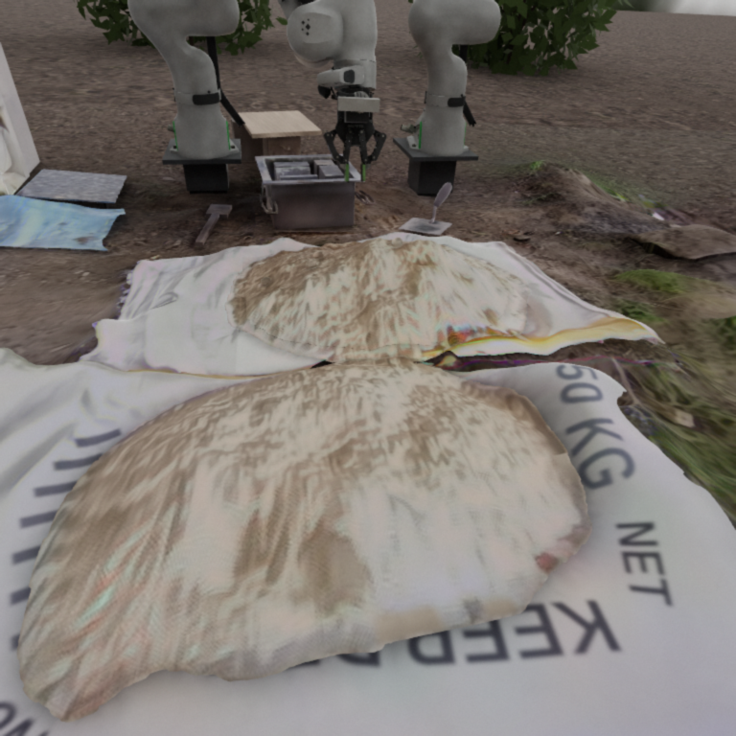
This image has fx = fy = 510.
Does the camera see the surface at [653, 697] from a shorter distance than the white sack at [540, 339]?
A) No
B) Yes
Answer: B
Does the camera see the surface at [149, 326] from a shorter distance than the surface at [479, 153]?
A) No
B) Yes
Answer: B
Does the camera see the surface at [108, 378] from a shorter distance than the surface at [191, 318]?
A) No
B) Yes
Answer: B
